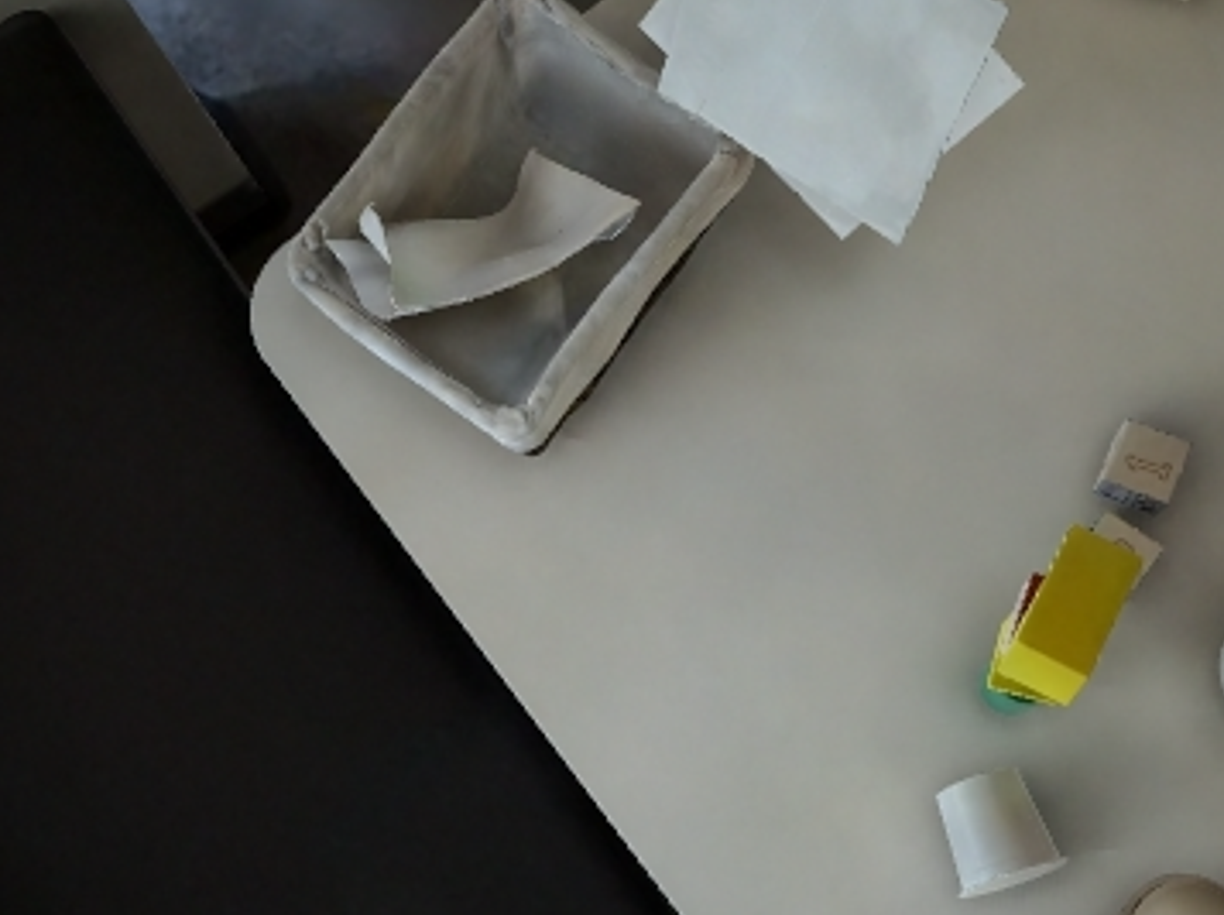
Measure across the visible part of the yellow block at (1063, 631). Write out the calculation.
True size ≈ 6.3 cm
Edges: (1035, 688), (1109, 541)
Size in pixels = √((1109 - 1035)² + (688 - 541)²) = 165 px
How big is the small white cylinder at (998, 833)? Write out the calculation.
True size ≈ 5.0 cm
Edges: (979, 775), (1015, 883)
Size in pixels = √((1015 - 979)² + (883 - 775)²) = 114 px
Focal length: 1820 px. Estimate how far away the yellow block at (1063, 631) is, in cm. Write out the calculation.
Depth = focal length × true size / size in pixels = 1820 × 6.3 / 165 = 69.5 cm
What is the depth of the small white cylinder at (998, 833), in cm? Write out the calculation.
Depth = focal length × true size / size in pixels = 1820 × 5.0 / 114 = 79.8 cm
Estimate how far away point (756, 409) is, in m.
0.87
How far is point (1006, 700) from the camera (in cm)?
78.6
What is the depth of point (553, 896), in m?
1.10
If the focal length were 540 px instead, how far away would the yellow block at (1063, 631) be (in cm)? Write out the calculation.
Depth = focal length × true size / size in pixels = 540 × 6.3 / 165 = 20.6 cm
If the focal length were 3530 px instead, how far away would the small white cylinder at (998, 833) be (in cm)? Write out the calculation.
Depth = focal length × true size / size in pixels = 3530 × 5.0 / 114 = 154.8 cm
